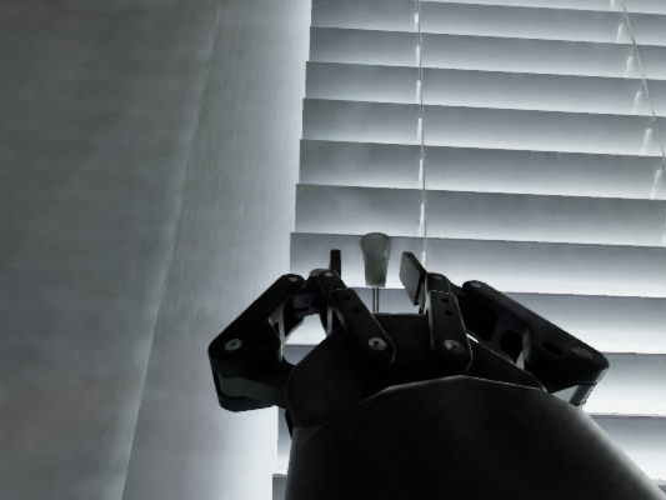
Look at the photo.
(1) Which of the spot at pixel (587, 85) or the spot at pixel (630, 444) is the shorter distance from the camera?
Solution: spot at pixel (630, 444)
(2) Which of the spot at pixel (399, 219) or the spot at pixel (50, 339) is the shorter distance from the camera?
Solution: spot at pixel (399, 219)
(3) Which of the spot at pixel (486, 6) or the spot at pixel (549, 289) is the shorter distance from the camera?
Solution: spot at pixel (549, 289)
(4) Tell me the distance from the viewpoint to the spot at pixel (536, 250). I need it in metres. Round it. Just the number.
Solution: 0.19
